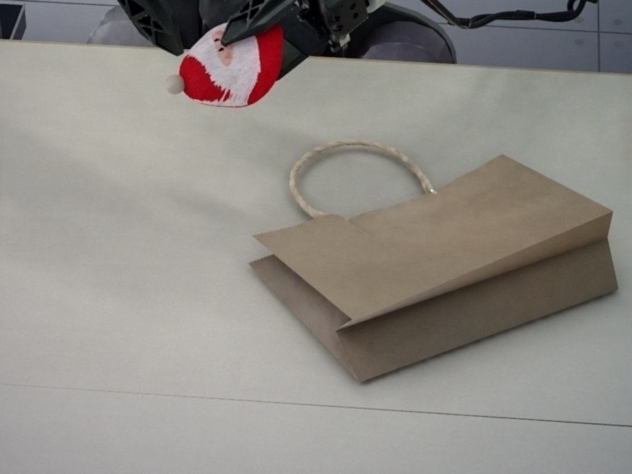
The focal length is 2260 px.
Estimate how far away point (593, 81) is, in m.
1.80
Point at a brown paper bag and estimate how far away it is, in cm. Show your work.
Location: (517, 223)
Edges: (271, 288), (561, 184)
Size in pixels = √((561 - 271)² + (288 - 184)²) = 308 px
True size ≈ 22.1 cm
Distance = focal length · true size / size in pixels = 2260 · 22.1 / 308 = 162.2 cm
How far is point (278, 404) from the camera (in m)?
1.51
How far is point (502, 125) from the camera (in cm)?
175.1
